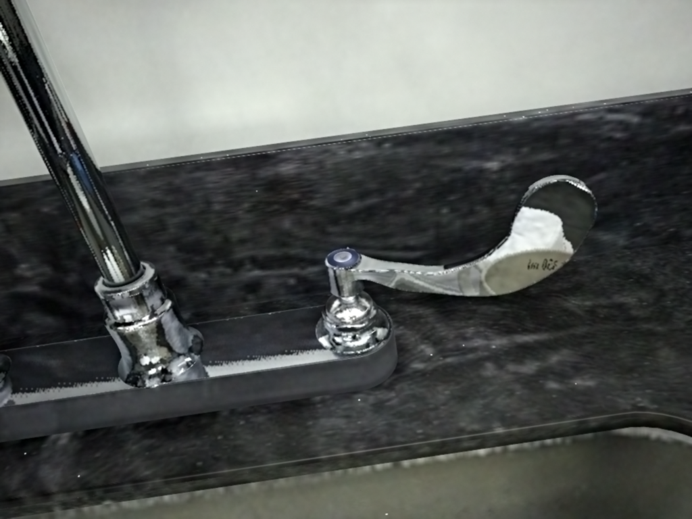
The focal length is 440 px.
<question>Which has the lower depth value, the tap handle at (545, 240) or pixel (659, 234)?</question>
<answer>tap handle at (545, 240)</answer>
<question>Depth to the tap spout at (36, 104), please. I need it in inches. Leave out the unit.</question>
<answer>5.9</answer>
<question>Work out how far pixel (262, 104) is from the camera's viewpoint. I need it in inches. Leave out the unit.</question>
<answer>9.2</answer>
